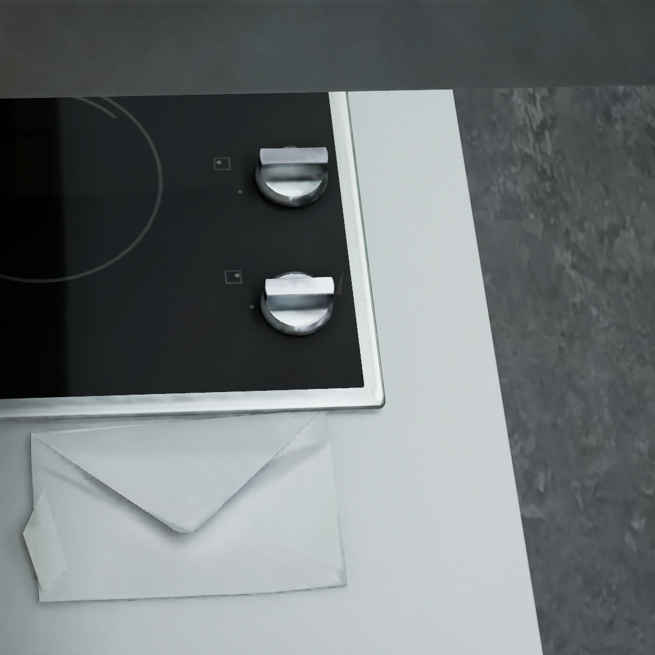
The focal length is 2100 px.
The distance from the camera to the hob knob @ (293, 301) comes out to 1176 millimetres.
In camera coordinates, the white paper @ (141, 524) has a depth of 1118 millimetres.
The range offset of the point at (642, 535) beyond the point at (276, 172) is 909 millimetres.
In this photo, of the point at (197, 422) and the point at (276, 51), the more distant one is the point at (197, 422).
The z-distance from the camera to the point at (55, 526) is 1113 millimetres.
